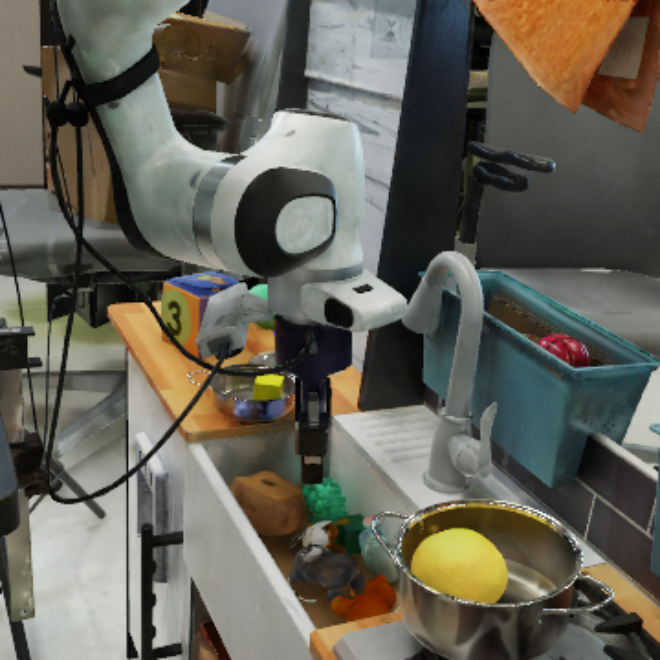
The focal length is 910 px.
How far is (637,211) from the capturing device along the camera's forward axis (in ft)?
6.468

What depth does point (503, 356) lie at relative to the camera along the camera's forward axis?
0.823 metres

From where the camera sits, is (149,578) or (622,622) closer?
(622,622)

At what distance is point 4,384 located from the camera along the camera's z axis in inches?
26.99

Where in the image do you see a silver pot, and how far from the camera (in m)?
[468, 631], 0.567 m

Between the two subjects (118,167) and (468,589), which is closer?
(468,589)

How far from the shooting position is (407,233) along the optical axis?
37.68 inches

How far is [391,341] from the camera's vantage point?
99.7cm

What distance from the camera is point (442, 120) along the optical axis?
92.7 cm

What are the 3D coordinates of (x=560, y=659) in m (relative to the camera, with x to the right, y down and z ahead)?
(0.154, 0.221, 0.596)

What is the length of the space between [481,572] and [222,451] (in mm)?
409

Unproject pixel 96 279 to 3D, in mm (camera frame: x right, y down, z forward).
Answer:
(-449, -96, 1782)

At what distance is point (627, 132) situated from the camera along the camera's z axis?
1.936 meters

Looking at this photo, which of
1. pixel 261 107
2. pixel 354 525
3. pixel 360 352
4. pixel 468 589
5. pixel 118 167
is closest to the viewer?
pixel 468 589

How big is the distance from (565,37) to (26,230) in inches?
53.36

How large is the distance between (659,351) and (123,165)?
1.133 meters

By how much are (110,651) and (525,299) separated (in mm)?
928

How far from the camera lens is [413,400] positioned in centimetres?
103.9
